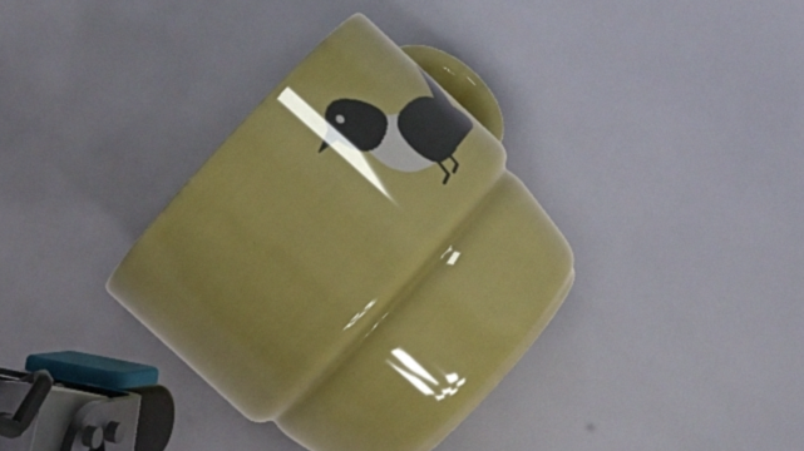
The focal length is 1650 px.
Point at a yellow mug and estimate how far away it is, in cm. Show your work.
Location: (355, 306)
Endpoints: (234, 130), (504, 375)
Span in pixels = √((504 − 234)² + (375 − 130)²) = 365 px
True span ≈ 7.5 cm
Distance = focal length × true span ÷ span in pixels = 1650 × 7.5 ÷ 365 = 33.9 cm
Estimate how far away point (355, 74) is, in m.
0.341
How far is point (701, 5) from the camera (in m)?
0.429
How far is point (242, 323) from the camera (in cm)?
33.8
